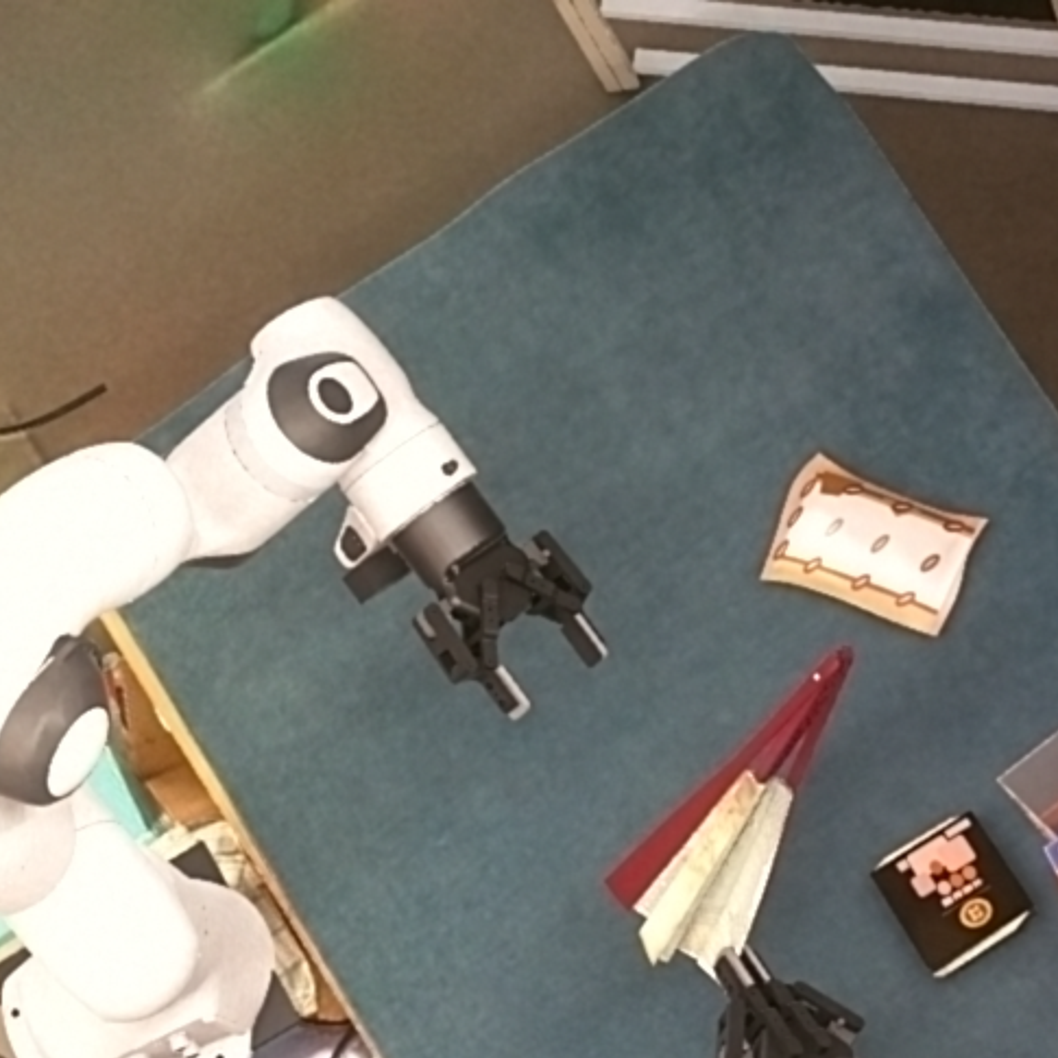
| the small black box near (936, 904) width estimate (m) | 0.09 |
| depth to the snack bag near (893, 561) (m) | 4.45 |
